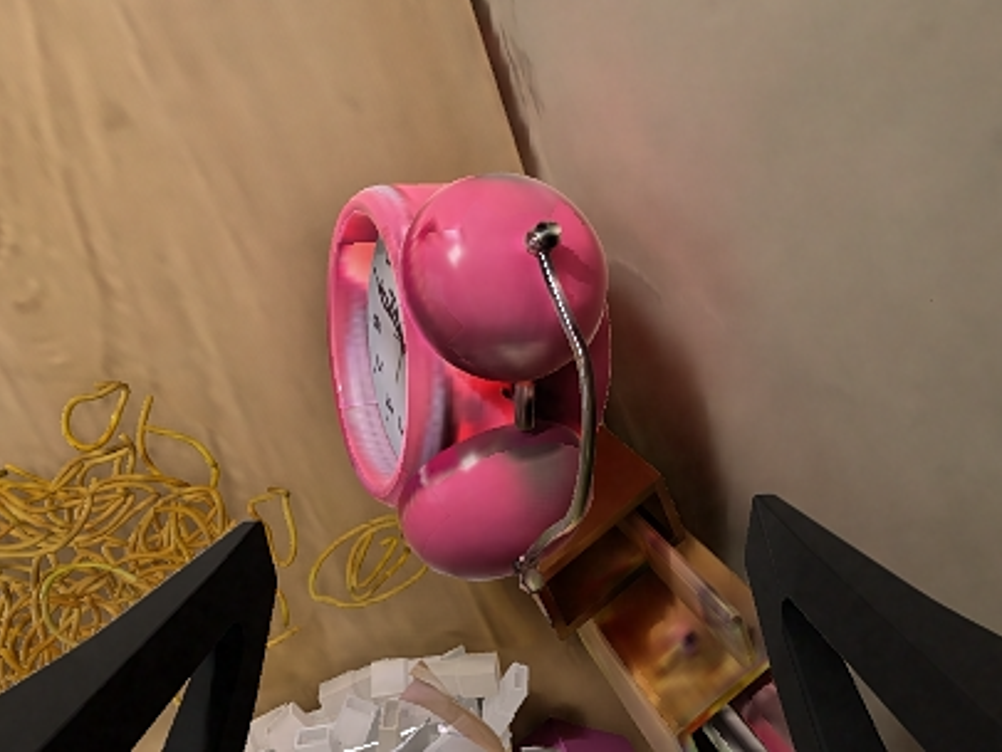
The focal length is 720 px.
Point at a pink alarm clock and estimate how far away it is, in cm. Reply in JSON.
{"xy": [488, 273], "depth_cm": 14.5}
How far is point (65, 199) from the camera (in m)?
0.221
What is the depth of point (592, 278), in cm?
15.5
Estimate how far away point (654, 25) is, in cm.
15.7
